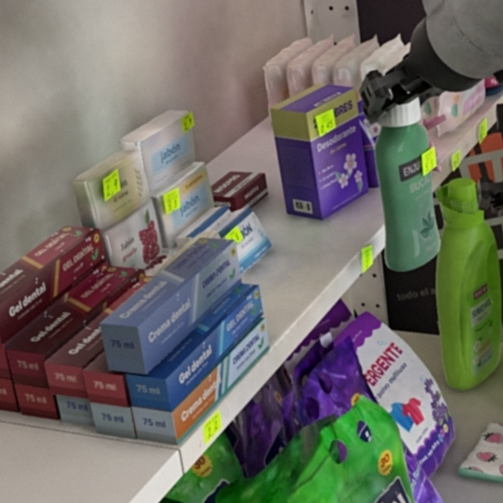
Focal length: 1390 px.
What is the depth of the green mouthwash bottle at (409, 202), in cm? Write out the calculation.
Real span ≈ 14.4 cm
Edges: (402, 126), (416, 268)
Span in pixels = sqrt((416 - 402)^2 + (268 - 126)^2) = 143 px
Distance from the camera = focal length * real span / span in pixels = 1390 * 14.4 / 143 = 140.0 cm
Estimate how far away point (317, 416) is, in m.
1.625
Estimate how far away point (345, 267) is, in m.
1.394
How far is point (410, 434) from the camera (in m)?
1.753
